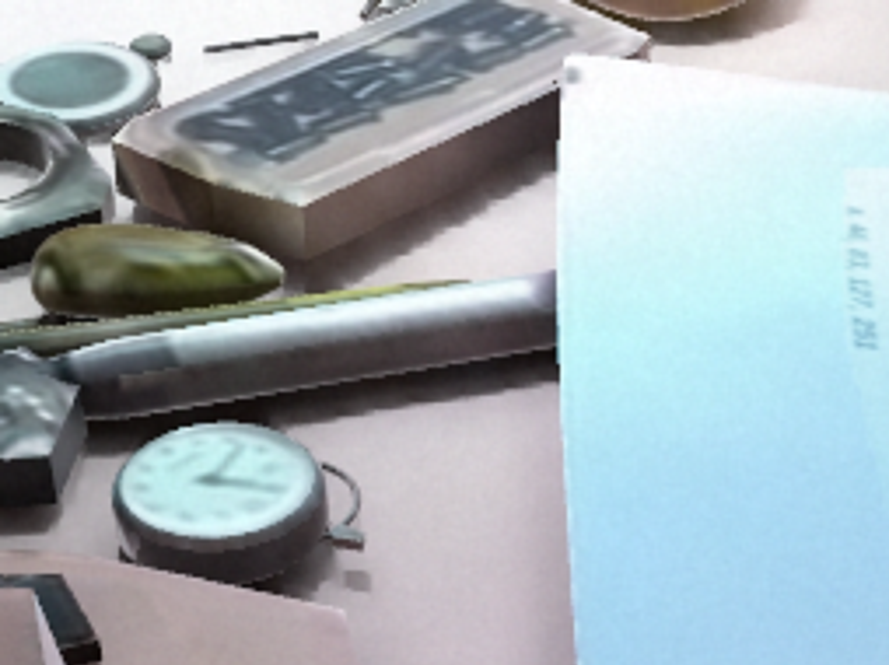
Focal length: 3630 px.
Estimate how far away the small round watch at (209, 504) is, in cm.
40.3
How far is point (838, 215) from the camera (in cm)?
45.7
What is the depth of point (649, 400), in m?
0.425
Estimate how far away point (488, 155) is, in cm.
48.1
